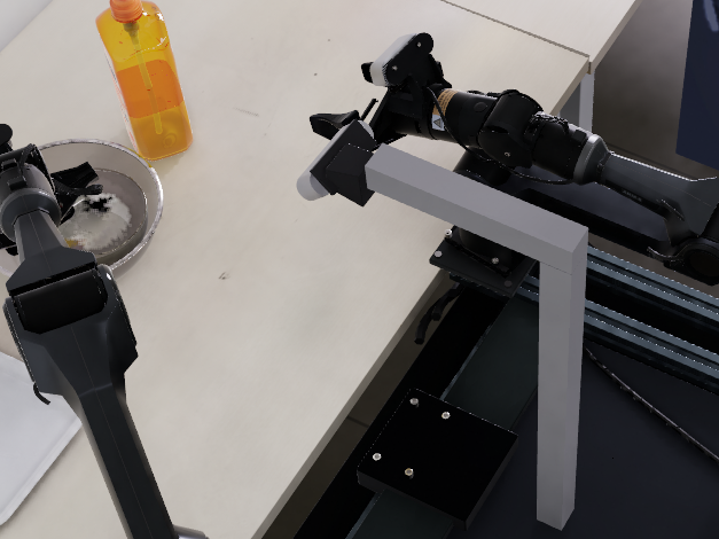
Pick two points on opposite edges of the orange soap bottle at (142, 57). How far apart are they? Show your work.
Real size: about 7.6 cm
Edge pixels: (110, 69), (171, 48)
Apparent size = sqrt((171 - 110)^2 + (69 - 48)^2) = 65 px
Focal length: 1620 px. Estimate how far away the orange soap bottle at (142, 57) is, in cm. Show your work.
Distance = focal length * real size / apparent size = 1620 * 7.6 / 65 = 189.4 cm
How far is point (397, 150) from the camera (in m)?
1.398
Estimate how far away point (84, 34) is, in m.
2.159
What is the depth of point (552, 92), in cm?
210.8
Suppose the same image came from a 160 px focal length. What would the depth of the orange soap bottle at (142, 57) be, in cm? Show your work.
Distance = focal length * real size / apparent size = 160 * 7.6 / 65 = 18.7 cm
